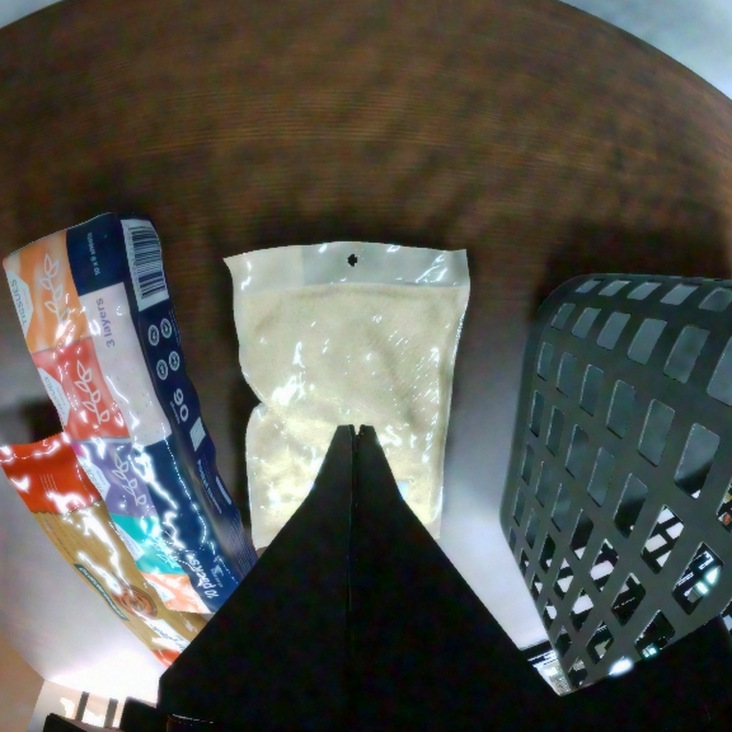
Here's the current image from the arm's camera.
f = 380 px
> What is the direct line distance between point (717, 596) and the dark grey plastic basket at pixel (695, 395)? I need it in mm.
67
> Judging from the image, how far is point (463, 273) from point (580, 553)? I need it in mm.
356
> How far away from the viewer does point (323, 248) sit? I need it in mm.
188
> the depth at point (717, 596)? I need it in mm.
67
> What's the depth of the dark grey plastic basket at pixel (695, 395) in this frame? I need it in mm.
92
> What is the distance between the camera and point (212, 79)? I need it in mm.
165
> Say whether point (229, 153) sits closer to the lens than point (108, 590) does. Yes or no?
yes
